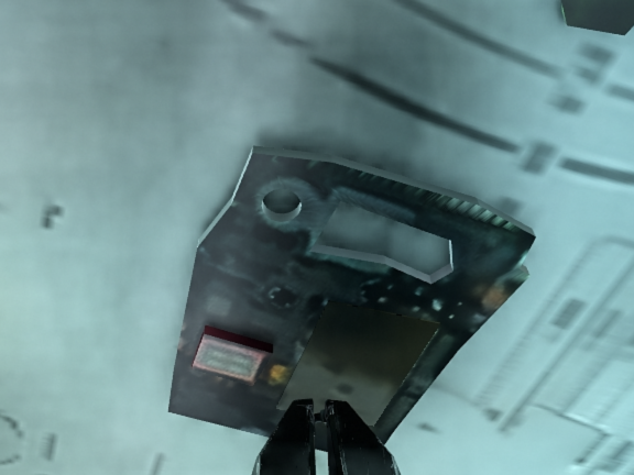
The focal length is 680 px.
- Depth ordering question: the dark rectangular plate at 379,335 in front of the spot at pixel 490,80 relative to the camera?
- no
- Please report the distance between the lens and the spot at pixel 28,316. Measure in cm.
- ~12.9 cm
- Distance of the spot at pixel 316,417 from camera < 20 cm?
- yes
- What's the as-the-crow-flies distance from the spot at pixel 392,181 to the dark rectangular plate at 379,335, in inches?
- ~1.3 in
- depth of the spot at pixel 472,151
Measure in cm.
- ~11.0 cm
